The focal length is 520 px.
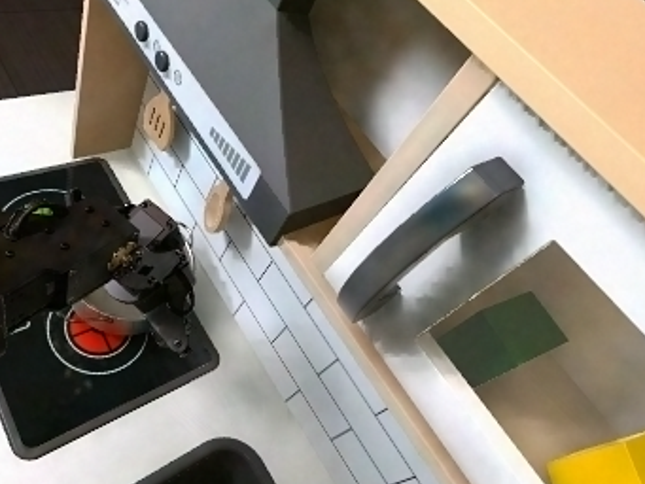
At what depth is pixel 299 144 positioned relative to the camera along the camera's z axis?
10.21 inches

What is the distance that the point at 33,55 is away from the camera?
132.7cm

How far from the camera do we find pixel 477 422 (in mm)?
218

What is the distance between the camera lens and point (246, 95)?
262 millimetres

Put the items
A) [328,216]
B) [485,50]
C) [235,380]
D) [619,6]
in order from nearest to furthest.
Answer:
[485,50] → [619,6] → [328,216] → [235,380]

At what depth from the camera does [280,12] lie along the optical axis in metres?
0.270

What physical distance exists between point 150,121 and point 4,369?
0.262 m

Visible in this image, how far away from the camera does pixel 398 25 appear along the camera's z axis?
11.91 inches

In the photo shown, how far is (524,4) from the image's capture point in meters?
0.181

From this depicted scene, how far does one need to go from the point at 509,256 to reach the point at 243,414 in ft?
1.160

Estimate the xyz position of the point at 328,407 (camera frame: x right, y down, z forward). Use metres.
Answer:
(0.000, 0.141, 0.452)

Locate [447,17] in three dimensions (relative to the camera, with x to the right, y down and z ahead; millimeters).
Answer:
(37, -70, 170)

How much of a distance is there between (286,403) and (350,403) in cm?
9.5

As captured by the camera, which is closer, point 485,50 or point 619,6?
point 485,50

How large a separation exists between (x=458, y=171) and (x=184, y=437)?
35.6 centimetres

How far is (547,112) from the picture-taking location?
159 millimetres
